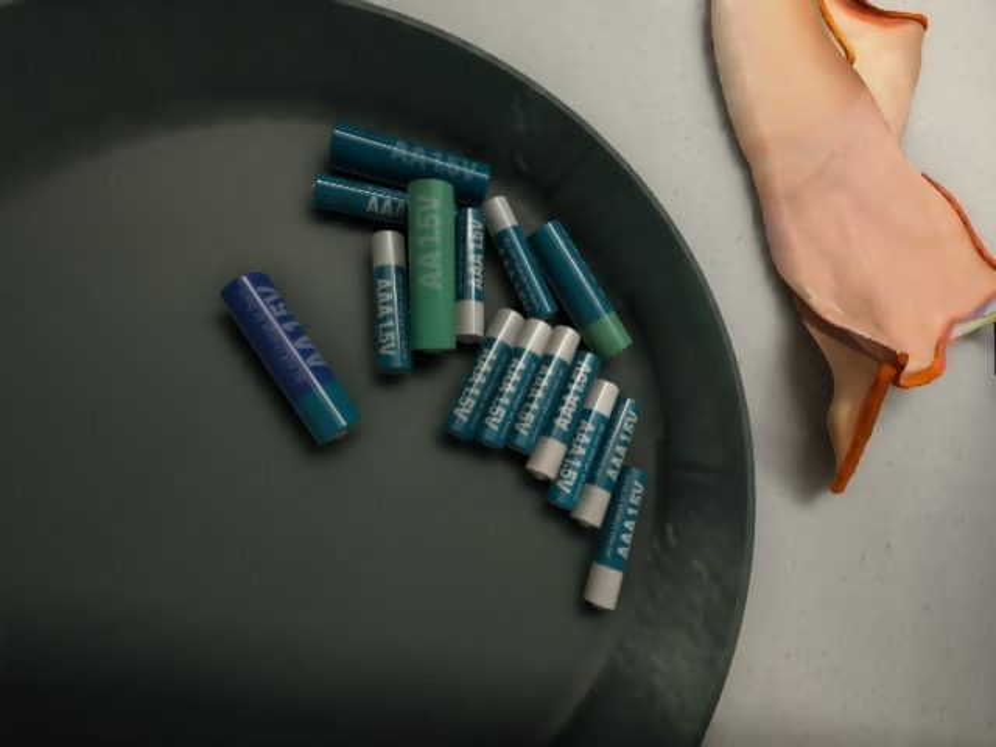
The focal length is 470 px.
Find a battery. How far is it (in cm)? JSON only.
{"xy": [551, 445], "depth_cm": 14.8}
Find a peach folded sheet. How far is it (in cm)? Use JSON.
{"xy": [895, 259], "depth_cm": 22.6}
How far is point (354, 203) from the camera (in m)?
0.15
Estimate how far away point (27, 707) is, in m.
0.11
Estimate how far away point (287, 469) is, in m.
0.13
